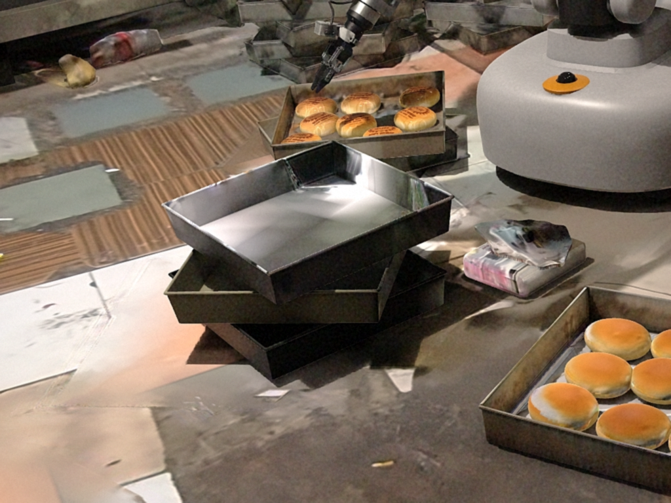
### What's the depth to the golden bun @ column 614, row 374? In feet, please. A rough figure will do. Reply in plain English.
From the viewpoint of this photo, the golden bun @ column 614, row 374 is 7 ft away.

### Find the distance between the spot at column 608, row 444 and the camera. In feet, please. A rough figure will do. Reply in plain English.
Relative to the camera, the spot at column 608, row 444 sits at a depth of 6 ft.

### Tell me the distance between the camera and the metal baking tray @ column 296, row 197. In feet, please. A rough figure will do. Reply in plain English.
The metal baking tray @ column 296, row 197 has a depth from the camera of 8 ft.

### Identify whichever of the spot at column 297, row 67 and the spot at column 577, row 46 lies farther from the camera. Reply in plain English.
As for the spot at column 297, row 67 and the spot at column 577, row 46, the farther away is the spot at column 297, row 67.

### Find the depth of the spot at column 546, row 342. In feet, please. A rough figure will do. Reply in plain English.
From where the picture was taken, the spot at column 546, row 342 is about 7 ft away.

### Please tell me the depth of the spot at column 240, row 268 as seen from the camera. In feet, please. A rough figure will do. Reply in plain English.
The spot at column 240, row 268 lies at roughly 7 ft from the camera.

